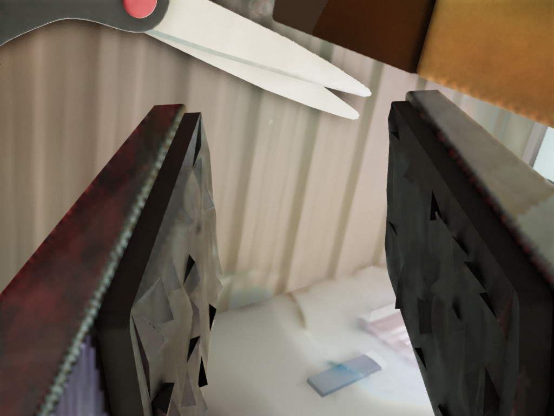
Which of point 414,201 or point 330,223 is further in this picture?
point 330,223

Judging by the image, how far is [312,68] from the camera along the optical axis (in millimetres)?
202

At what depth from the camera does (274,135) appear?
0.701 ft

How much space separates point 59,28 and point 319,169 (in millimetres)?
112

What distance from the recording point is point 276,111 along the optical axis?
209mm

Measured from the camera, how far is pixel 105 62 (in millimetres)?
164

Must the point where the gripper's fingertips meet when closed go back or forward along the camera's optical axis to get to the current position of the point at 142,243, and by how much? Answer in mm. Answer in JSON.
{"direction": "back", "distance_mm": 36}

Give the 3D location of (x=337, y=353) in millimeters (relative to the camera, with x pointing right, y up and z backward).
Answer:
(29, -70, -303)

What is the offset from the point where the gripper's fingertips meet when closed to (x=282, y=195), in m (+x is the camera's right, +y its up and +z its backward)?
(-0.001, 0.003, -0.149)

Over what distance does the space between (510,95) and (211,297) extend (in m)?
0.173

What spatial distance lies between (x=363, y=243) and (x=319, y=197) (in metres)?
0.044

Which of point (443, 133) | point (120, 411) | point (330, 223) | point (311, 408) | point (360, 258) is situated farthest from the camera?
point (311, 408)

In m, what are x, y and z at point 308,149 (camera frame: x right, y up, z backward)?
(0.011, 0.021, -0.228)

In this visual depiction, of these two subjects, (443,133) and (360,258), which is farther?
(360,258)

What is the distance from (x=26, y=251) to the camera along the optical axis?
0.174 metres

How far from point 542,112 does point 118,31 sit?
5.39 inches

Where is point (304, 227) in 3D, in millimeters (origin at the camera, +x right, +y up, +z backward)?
(11, -8, -246)

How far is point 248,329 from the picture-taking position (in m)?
0.252

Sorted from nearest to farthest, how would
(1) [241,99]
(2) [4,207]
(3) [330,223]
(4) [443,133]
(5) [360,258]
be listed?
(4) [443,133]
(2) [4,207]
(1) [241,99]
(3) [330,223]
(5) [360,258]

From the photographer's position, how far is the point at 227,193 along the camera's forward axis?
212 mm

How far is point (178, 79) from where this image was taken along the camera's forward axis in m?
0.180

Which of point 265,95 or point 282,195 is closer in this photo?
point 265,95

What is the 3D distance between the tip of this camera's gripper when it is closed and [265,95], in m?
0.127

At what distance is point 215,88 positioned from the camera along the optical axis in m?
0.190

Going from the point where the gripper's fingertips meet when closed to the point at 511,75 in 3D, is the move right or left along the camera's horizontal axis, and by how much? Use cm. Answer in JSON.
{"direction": "right", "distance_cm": 7.7}

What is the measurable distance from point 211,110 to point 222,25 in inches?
1.13

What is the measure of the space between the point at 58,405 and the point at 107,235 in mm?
17
